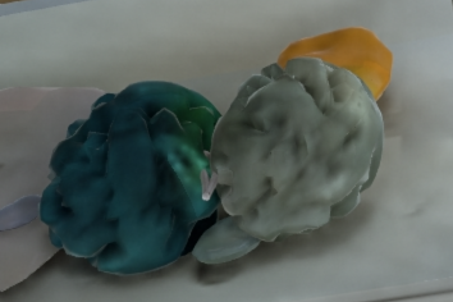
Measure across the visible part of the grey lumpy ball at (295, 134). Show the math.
Actual span ~ 10.9 cm
Edge pixels: (283, 240), (304, 56)
Span in the image = sqrt((304 - 283)**2 + (240 - 56)**2) = 185 px
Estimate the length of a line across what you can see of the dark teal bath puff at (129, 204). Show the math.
Actual span ~ 12.0 cm
Edge pixels: (128, 276), (131, 84)
Span in the image = sqrt((131 - 128)**2 + (276 - 84)**2) = 192 px
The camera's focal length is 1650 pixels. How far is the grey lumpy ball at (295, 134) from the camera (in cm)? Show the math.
Distance = focal length * actual span / span in the image = 1650 * 10.9 / 185 = 97.2 cm
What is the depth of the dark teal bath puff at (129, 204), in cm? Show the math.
Distance = focal length * actual span / span in the image = 1650 * 12.0 / 192 = 103.1 cm
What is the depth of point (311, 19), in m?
1.231
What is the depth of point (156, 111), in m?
1.001
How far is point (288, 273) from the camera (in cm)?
96.0
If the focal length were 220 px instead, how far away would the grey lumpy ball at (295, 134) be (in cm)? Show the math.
Distance = focal length * actual span / span in the image = 220 * 10.9 / 185 = 13.0 cm
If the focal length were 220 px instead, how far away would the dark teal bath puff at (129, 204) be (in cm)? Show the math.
Distance = focal length * actual span / span in the image = 220 * 12.0 / 192 = 13.8 cm
